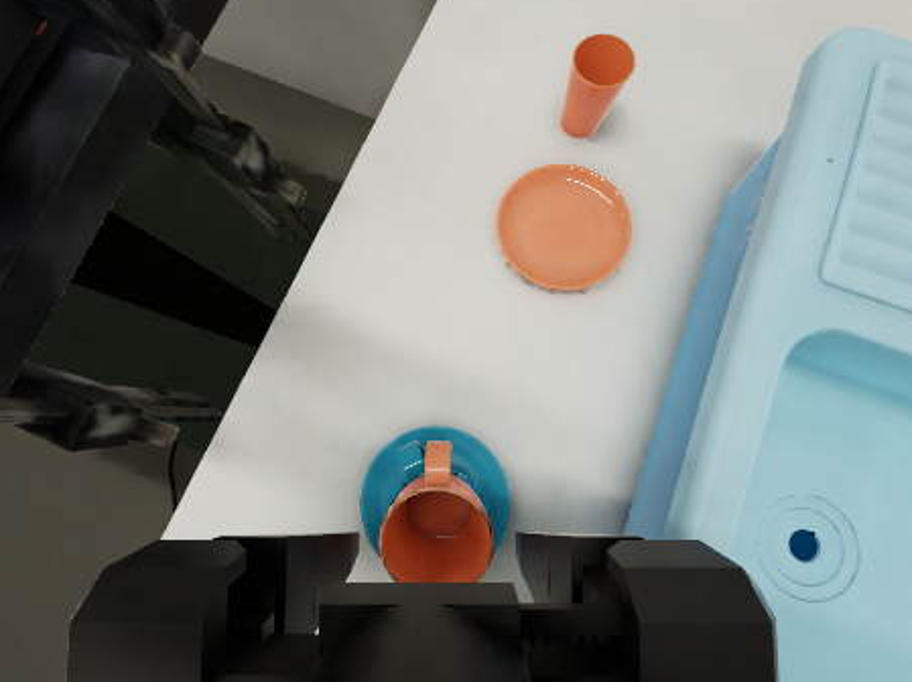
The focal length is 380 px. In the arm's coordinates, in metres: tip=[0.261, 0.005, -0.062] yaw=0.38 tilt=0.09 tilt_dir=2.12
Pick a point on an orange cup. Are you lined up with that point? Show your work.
Orange cup: at (437, 534)
Going straight down, the gripper lands at: (440, 520)
Gap right in the image ≈ -0.002 m
Gap up in the image ≈ -0.009 m
Image right, in the arm's axes = (cos(yaw), sin(yaw)) = (cos(0.38), sin(0.38)) = (0.929, 0.371)
Image up, in the arm's axes = (-sin(yaw), cos(yaw)) = (-0.371, 0.929)
Move = gap right * image right + gap up * image up = -0.002 * (0.929, 0.371) + (-0.009) * (-0.371, 0.929) = (0.001, -0.009) m
Target = tip + move = (0.261, 0.005) + (0.001, -0.009) = (0.262, -0.004) m
Length of the move = sqrt(0.001^2 + (-0.009)^2) = 0.009 m
Lined up (within 0.02 m)? 0.009 < 0.02, so yes
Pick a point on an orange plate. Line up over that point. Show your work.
Orange plate: at (563, 226)
Going straight down, the gripper lands at: (440, 520)
Gap right in the image ≈ 0.090 m
Gap up in the image ≈ 0.203 m
Image right, in the arm's axes = (cos(yaw), sin(yaw)) = (cos(0.38), sin(0.38)) = (0.929, 0.371)
Image up, in the arm's axes = (-sin(yaw), cos(yaw)) = (-0.371, 0.929)
Move = gap right * image right + gap up * image up = 0.090 * (0.929, 0.371) + 0.203 * (-0.371, 0.929) = (0.008, 0.222) m
Target = tip + move = (0.261, 0.005) + (0.008, 0.222) = (0.269, 0.227) m
Length of the move = sqrt(0.008^2 + 0.222^2) = 0.222 m
Lined up before moving (within 0.02 m)? 0.222 >= 0.02, so no
